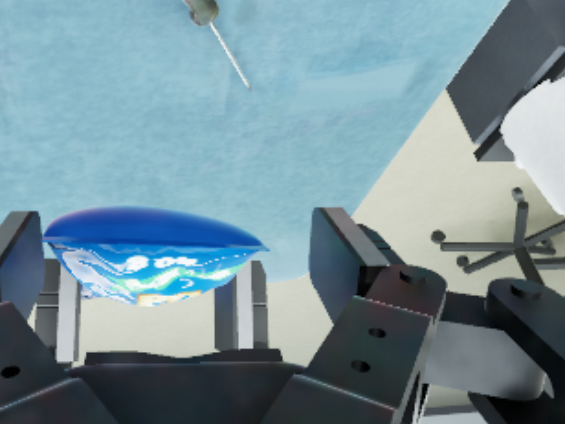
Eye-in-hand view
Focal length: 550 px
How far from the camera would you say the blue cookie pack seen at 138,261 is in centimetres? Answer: 13.0 centimeters.
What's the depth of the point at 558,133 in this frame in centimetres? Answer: 56.7 centimeters.
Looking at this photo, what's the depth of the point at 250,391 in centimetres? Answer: 8.0 centimeters.
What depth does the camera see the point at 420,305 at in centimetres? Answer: 10.4 centimeters.
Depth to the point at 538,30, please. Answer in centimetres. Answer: 56.7 centimeters.
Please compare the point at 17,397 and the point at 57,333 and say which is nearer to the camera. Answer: The point at 17,397.
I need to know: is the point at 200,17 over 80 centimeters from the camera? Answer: No.
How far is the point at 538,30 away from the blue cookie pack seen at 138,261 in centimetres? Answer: 54.4 centimeters.
